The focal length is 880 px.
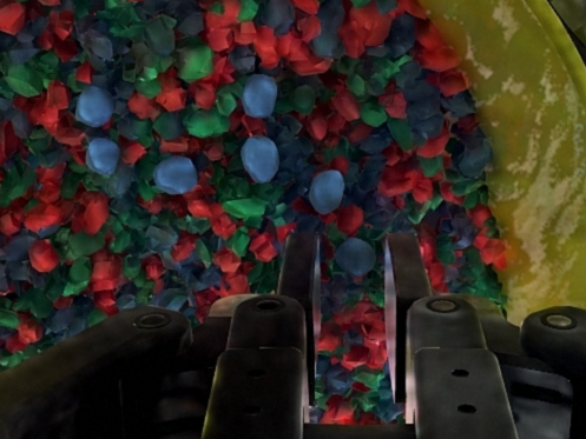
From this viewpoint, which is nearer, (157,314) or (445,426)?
(445,426)

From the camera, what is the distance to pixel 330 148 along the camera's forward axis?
0.661 ft

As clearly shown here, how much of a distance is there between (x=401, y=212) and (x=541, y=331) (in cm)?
7.8

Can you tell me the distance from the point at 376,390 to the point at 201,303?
1.84 inches

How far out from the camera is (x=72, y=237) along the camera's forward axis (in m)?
0.21

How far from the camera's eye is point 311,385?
160 mm

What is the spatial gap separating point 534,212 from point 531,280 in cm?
1.6

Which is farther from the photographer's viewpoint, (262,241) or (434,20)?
(262,241)

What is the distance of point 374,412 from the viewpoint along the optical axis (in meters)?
0.21

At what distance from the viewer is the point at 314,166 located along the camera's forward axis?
0.20 m

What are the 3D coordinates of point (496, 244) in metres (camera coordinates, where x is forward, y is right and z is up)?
(0.193, 0.045, -0.006)

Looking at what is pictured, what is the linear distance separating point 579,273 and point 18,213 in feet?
0.42

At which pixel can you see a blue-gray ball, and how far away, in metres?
(353, 261), 0.197 metres

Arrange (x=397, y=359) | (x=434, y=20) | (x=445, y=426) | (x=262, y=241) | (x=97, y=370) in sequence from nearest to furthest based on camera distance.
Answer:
(x=445, y=426), (x=97, y=370), (x=397, y=359), (x=434, y=20), (x=262, y=241)

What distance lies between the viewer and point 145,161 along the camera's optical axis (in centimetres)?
19.7

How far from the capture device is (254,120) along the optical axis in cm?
19.4

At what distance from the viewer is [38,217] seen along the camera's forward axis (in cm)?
20.6

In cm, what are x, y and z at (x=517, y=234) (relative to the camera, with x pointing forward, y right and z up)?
(19.1, 4.9, -0.3)
